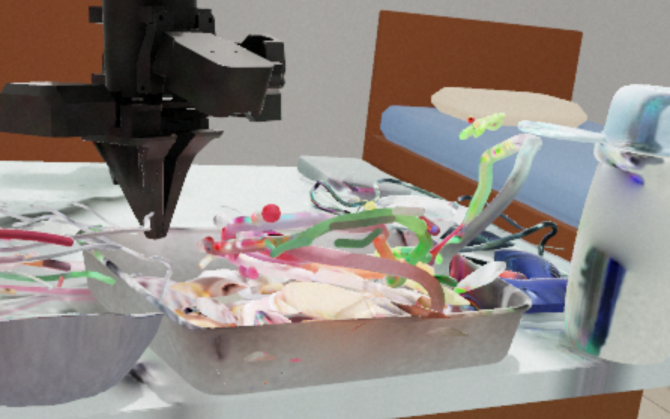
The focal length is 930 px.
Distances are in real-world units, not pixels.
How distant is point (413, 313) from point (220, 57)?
7.32 inches

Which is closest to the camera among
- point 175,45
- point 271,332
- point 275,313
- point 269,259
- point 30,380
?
point 30,380

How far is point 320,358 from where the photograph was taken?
0.527 meters

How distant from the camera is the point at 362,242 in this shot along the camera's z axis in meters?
0.521

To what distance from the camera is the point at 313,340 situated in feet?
1.710

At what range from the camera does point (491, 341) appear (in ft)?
1.900

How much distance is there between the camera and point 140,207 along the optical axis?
0.600m

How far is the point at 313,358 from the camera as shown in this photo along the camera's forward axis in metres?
0.525

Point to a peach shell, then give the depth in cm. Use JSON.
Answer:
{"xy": [332, 296], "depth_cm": 57.1}

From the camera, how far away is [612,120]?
0.607 metres

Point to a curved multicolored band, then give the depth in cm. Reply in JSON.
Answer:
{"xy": [479, 217], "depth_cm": 57.6}

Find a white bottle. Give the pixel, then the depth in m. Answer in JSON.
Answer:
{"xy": [631, 260], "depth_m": 0.595}

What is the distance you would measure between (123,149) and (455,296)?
231mm

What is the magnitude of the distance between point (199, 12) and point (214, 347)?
0.211 m

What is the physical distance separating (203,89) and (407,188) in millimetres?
480

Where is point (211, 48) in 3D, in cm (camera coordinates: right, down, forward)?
(-7.2, -9.4, 54.9)

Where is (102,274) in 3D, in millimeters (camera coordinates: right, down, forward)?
(-146, 41, 598)

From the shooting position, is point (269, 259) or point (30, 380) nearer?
point (30, 380)

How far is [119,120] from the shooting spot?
0.564 m

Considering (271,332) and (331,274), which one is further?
(331,274)
